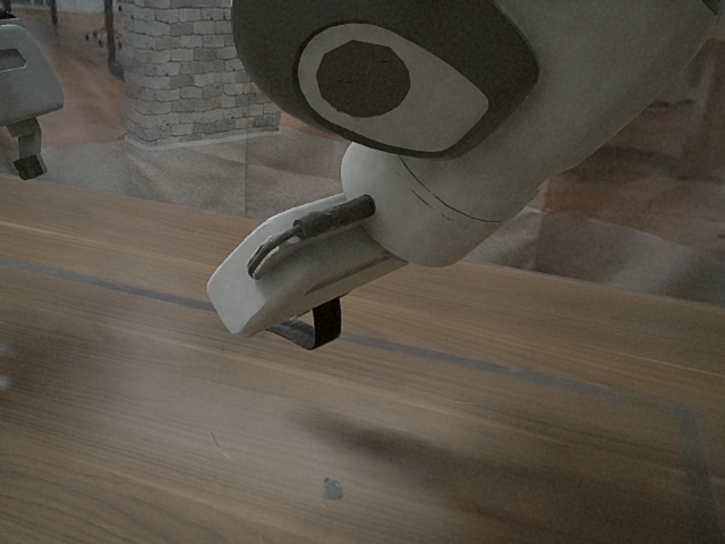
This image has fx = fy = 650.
how far between point (220, 155) and point (100, 441)
Use millimeters. Answer in JSON.
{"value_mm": 577}

Point (50, 444) or point (605, 74): which one is nearer the camera? Answer in JSON.
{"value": "point (605, 74)"}

camera to point (309, 251) distance pls
Use millimeters. Answer in JSON.
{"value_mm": 307}

how far away is point (100, 441) from the camera in this shot
Use millimeters. Answer in JSON.
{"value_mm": 527}

Work out how far point (605, 74) is from point (309, 251). Use millimeters. Answer in JSON.
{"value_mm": 147}

Depth of point (220, 155) minus depth of point (719, 201)? Use millimeters. Answer in JSON.
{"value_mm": 235}

Find the real distance, not the image one, between point (719, 201) and point (630, 271). Use millimeters. Answer in JSON.
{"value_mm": 136}

What is the depth value of point (630, 271)? Use millimeters. Answer in JSON.
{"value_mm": 852}

